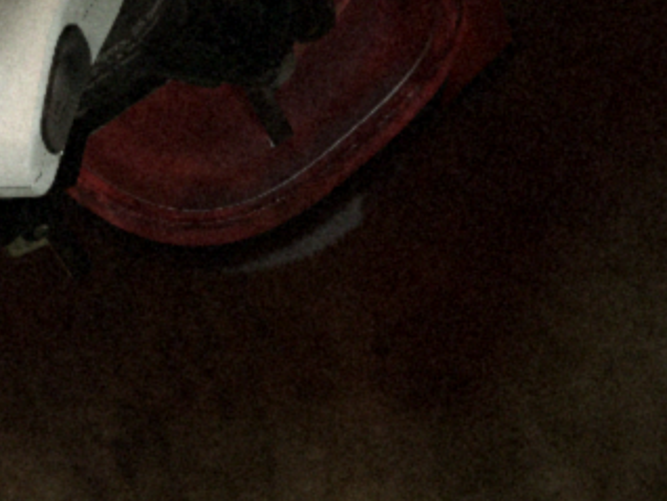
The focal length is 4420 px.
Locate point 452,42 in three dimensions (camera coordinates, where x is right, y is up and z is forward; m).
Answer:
(0.039, 0.069, 1.466)

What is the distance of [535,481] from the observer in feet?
4.56

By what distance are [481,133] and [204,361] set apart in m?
0.12

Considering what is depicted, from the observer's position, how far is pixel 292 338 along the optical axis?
142.6 cm

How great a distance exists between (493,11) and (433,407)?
0.497 feet

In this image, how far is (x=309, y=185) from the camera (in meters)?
1.44

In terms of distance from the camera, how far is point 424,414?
55.39 inches

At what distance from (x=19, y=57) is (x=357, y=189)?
0.36 metres

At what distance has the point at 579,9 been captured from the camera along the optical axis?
4.874 ft

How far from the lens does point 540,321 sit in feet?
4.66

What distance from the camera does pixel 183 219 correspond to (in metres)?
1.44

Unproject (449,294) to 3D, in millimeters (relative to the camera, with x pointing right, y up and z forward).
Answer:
(38, -14, 1430)

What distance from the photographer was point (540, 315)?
142.3cm

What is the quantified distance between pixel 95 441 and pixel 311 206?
0.11 m

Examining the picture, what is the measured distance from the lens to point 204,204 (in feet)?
4.75

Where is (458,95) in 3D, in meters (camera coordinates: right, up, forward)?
(0.042, 0.052, 1.471)
